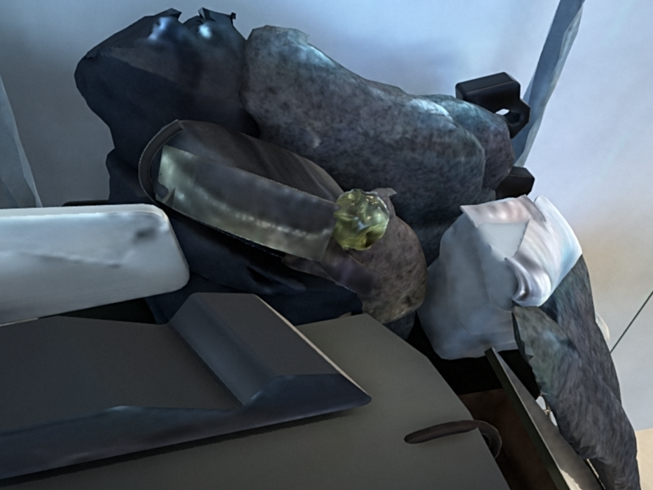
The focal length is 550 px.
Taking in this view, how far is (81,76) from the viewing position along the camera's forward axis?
1.144 feet

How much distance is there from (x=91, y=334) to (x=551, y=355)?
8.33 inches

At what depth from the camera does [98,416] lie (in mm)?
219

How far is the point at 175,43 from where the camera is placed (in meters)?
0.314

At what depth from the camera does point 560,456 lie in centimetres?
33.8

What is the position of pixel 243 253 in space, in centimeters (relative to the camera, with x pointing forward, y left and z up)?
(29.7, 4.5, -0.5)

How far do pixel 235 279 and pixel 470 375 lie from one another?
0.216 meters

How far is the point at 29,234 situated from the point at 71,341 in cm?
6.4

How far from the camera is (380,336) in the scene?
0.307 meters

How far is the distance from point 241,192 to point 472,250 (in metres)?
0.136

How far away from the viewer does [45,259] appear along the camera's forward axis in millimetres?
278

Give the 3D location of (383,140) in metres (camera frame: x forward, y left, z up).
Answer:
(0.342, -0.036, 0.066)

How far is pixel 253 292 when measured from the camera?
1.005 feet

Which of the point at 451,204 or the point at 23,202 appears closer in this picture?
the point at 451,204

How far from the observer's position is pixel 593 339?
36.8 centimetres

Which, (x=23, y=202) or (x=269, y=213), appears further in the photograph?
(x=23, y=202)

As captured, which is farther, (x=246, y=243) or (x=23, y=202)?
(x=23, y=202)

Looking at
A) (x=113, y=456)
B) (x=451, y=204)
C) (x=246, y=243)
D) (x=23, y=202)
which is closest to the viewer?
(x=113, y=456)

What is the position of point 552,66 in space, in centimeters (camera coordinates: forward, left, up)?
(52.4, -21.7, 17.1)

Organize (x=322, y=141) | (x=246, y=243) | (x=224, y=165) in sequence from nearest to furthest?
1. (x=224, y=165)
2. (x=246, y=243)
3. (x=322, y=141)

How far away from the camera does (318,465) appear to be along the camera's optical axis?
24.8 centimetres

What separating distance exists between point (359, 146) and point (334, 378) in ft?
0.521

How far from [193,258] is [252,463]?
0.113m
